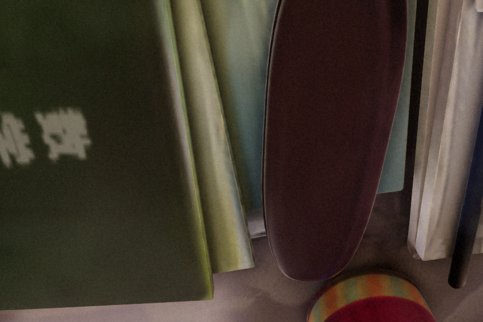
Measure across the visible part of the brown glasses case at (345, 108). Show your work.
Real size ≈ 5.6 cm
Edges: (264, 99), (395, 114)
Size in pixels = √((395 − 264)² + (114 − 99)²) = 132 px
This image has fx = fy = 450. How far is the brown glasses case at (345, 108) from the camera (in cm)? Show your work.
Depth = focal length × real size ÷ size in pixels = 450 × 5.6 ÷ 132 = 19.1 cm
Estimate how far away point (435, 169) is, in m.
0.22
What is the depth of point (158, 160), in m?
0.21
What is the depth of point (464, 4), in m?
0.18
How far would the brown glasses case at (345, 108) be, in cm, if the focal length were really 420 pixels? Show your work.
Depth = focal length × real size ÷ size in pixels = 420 × 5.6 ÷ 132 = 17.8 cm
